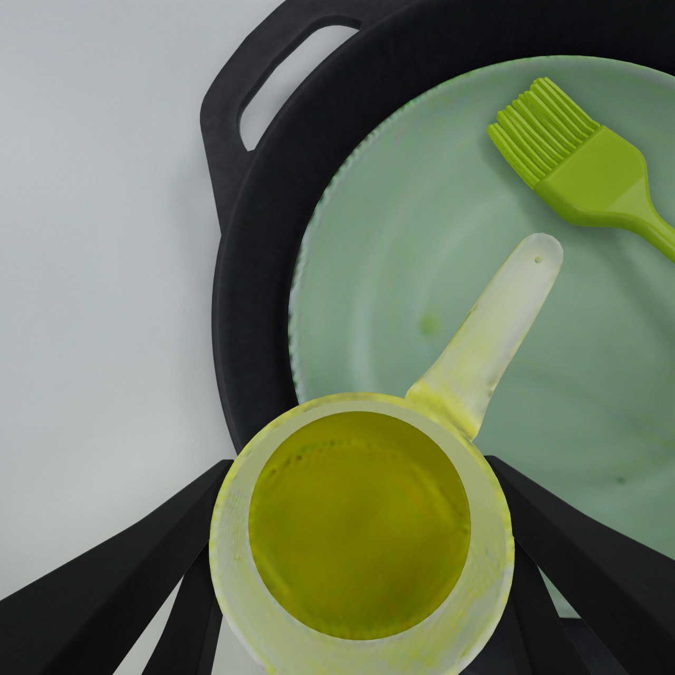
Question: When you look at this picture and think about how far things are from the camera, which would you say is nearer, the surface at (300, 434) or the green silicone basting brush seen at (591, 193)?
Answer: the surface at (300, 434)

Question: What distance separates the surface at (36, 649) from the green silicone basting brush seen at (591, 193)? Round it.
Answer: roughly 7 inches

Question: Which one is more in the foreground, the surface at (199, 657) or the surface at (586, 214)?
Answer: the surface at (199, 657)

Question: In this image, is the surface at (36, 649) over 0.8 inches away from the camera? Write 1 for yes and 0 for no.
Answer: 1

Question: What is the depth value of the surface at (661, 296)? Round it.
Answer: roughly 7 inches

